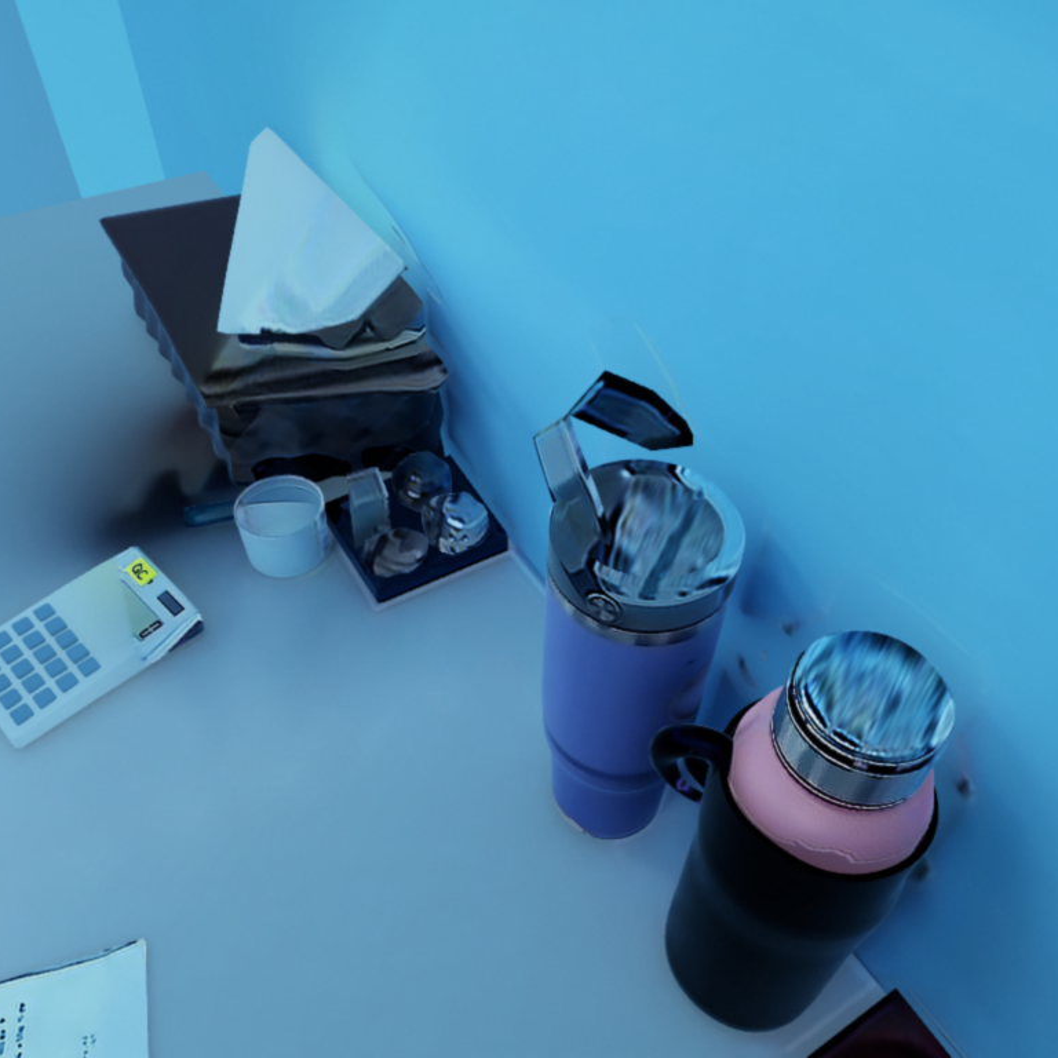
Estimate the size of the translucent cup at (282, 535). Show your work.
True size ≈ 7.9 cm
Edges: (274, 476), (288, 577)
Apparent size = √((288 − 274)² + (577 − 476)²) = 102 px
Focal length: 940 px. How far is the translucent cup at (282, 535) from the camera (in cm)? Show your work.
Distance from the camera = focal length × true size / apparent size = 940 × 7.9 / 102 = 72.8 cm
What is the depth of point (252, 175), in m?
0.811
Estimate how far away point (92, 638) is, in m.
0.649
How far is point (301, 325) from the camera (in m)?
0.658
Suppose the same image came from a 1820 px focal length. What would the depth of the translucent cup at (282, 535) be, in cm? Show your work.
Distance from the camera = focal length × true size / apparent size = 1820 × 7.9 / 102 = 141.0 cm
